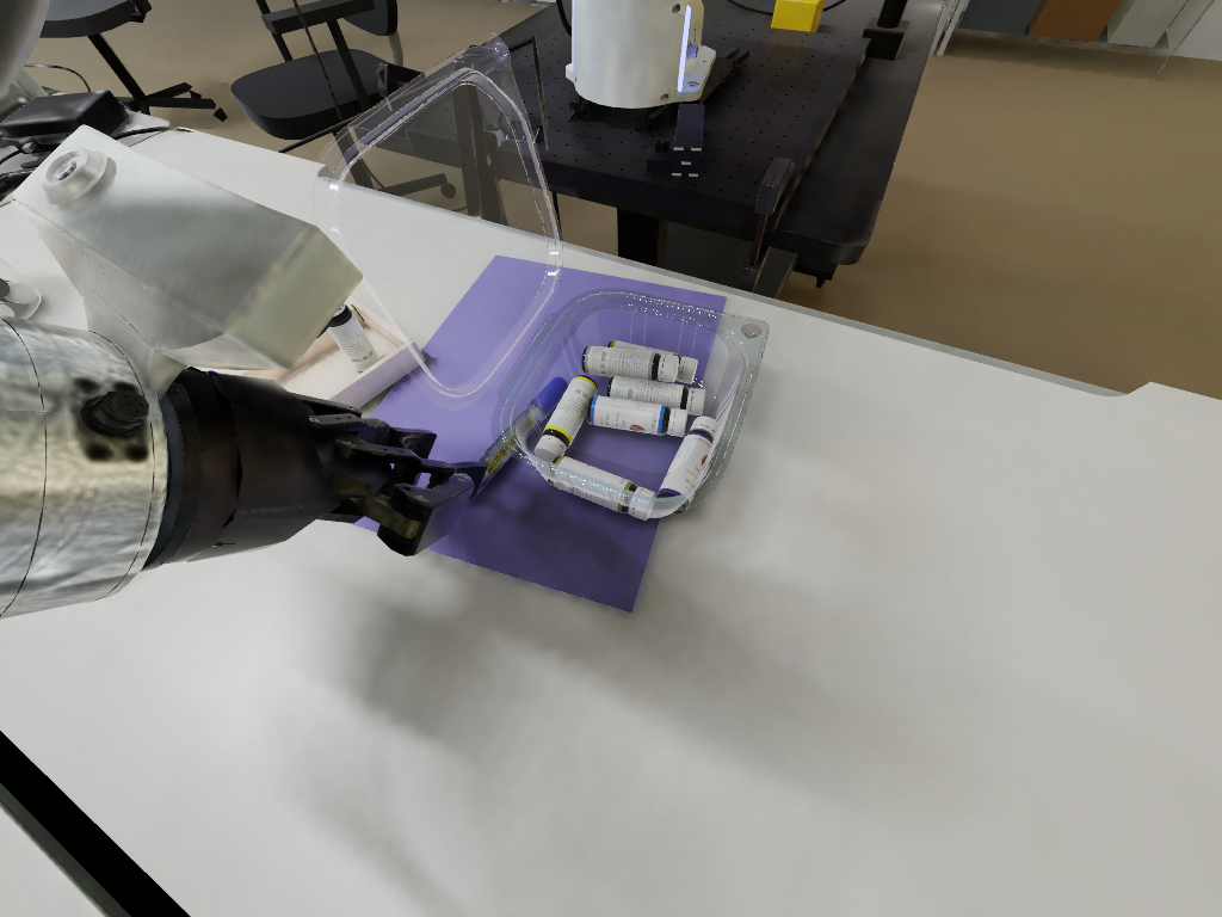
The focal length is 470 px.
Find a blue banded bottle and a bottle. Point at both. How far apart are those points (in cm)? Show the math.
Blue banded bottle: pixel (604, 411), depth: about 36.3 cm
Bottle: pixel (596, 364), depth: about 38.2 cm
Difference across the image: about 4.0 cm
Depth difference = 38.2 - 36.3 = 1.9 cm
Total distance = sqrt(difference across the image^2 + depth difference^2) = sqrt(4.0^2 + 1.9^2) = 4.4 cm
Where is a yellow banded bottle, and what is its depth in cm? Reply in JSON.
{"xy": [579, 398], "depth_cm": 37.0}
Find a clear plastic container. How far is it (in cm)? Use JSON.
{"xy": [464, 135], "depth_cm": 26.7}
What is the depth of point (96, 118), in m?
0.71
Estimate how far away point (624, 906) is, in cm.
22.8
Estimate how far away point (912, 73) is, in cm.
72.4
